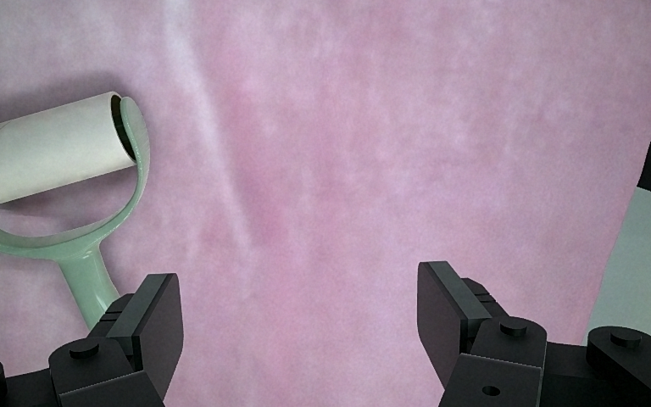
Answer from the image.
<question>Before grasping the lint roller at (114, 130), should you move the gripper right? (yes/no)</question>
<answer>No</answer>
<question>Give the two-axis move, ignoring depth, that centers the gripper on point (43, 119). (in cm) A rough figure will do. Reply in plain English.</question>
<answer>Needs 14 cm left and 3 cm up to point at point (43, 119).</answer>
<question>How far are you from point (16, 138)? Measure from the fingertips. (in cm) A rough figure will do. Reply in plain English.</question>
<answer>Around 24 cm to point (16, 138).</answer>
<question>If the hand keeps moving straight where it points, how far until the fingertips are level with the lint roller in cm? A rough figure will do. Reply in plain English.</question>
<answer>18 cm along the approach axis.</answer>
